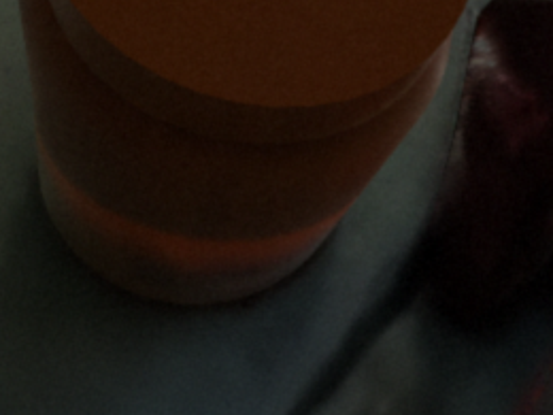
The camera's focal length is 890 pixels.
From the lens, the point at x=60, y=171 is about 219mm away.
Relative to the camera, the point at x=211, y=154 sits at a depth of 174mm.
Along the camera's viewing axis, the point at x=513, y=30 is 305mm out.
